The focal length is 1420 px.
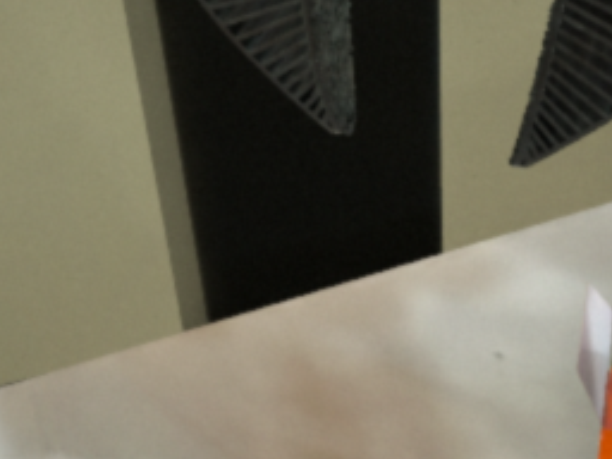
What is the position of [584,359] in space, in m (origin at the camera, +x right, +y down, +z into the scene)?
(0.075, 0.035, 0.379)

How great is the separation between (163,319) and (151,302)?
0.036 m

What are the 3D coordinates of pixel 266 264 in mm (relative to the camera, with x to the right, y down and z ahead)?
(-23, 20, 817)

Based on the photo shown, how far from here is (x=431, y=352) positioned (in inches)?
18.52

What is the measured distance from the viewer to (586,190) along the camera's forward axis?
1884 millimetres

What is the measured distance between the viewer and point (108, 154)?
2017 mm

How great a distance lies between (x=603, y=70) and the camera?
0.913 ft

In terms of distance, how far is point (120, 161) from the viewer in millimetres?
2002

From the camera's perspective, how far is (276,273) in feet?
2.704

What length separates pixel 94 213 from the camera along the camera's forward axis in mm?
1918

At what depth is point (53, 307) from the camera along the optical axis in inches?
70.21

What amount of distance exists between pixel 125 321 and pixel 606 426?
4.637 ft

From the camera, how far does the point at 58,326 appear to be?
5.763 feet

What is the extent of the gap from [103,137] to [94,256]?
259 mm

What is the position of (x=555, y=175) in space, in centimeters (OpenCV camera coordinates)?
(33.9, -7.3, 191.1)

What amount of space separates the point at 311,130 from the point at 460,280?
0.934ft
